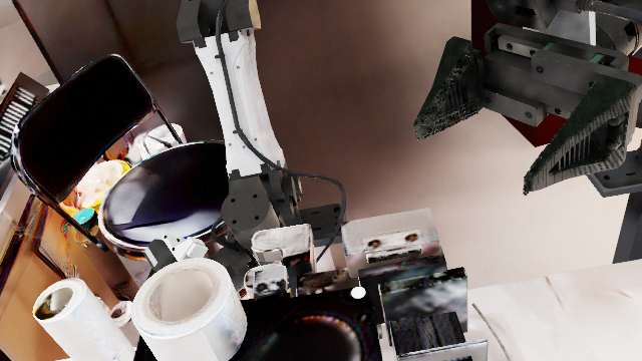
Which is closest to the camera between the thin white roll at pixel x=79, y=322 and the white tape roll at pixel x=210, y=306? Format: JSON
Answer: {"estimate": "white tape roll"}
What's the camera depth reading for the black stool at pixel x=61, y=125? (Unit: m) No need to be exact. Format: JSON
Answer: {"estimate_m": 1.10}
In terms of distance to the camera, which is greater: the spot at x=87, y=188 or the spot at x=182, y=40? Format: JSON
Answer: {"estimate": "spot at x=87, y=188"}
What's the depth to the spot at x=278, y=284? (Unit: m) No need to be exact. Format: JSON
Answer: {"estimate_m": 0.36}
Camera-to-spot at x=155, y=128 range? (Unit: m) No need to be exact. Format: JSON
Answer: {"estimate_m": 1.52}
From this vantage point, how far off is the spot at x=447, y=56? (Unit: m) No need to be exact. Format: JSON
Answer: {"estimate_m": 0.38}
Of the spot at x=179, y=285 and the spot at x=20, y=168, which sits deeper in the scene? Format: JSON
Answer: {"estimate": "spot at x=20, y=168"}
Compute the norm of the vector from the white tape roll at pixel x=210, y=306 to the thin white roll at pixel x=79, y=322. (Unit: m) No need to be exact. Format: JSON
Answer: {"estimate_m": 0.27}
